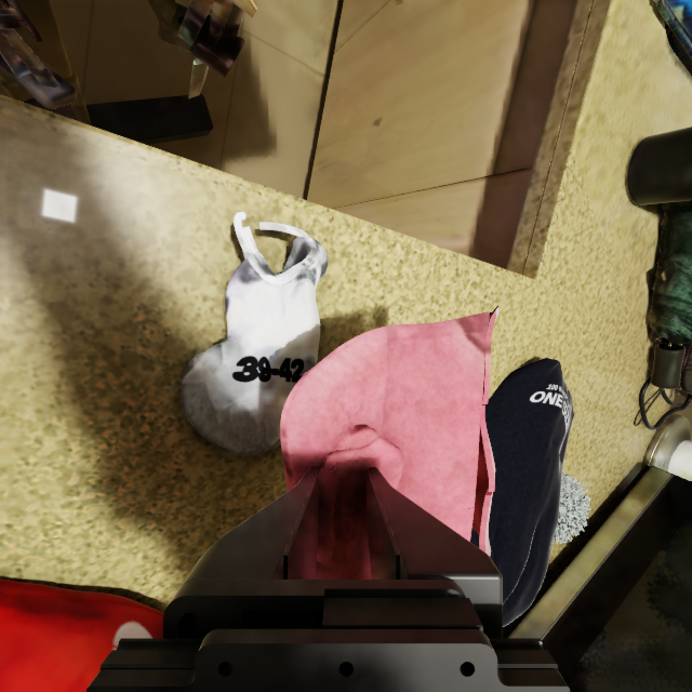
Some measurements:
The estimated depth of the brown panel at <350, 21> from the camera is 89.8 centimetres.
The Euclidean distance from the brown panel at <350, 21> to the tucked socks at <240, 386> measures 104.9 centimetres.
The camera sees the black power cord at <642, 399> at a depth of 56.0 centimetres.
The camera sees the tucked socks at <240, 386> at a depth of 22.1 centimetres.
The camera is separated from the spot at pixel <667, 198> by 41.2 centimetres.
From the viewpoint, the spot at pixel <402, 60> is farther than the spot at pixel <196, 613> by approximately 62.3 centimetres.
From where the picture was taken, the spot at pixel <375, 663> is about 6.2 centimetres away.
